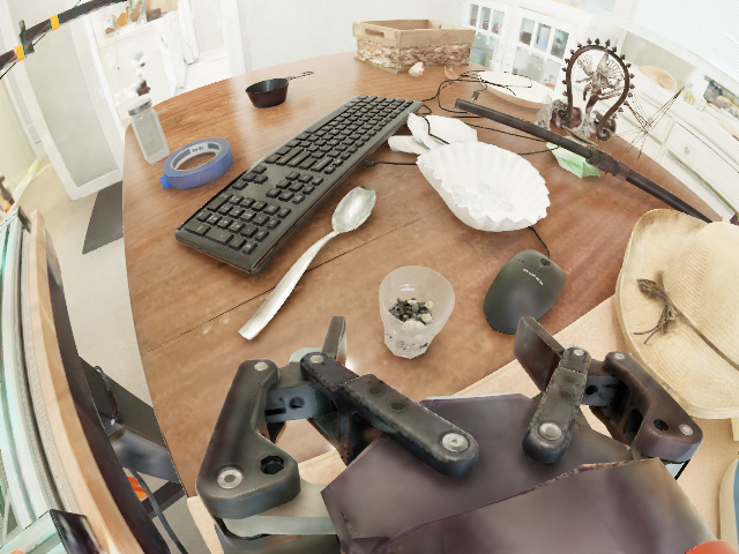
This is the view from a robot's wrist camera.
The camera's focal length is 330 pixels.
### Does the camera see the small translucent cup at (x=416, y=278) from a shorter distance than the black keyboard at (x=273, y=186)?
Yes

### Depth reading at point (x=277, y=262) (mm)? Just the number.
324

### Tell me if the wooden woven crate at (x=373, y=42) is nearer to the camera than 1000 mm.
Yes

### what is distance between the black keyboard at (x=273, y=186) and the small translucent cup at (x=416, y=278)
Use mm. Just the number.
226

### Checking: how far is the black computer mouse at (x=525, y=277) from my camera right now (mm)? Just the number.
274

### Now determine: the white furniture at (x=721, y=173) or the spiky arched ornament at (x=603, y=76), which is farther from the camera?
white furniture

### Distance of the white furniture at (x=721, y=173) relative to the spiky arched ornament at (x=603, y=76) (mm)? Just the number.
1253

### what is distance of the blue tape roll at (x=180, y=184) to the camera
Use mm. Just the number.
396

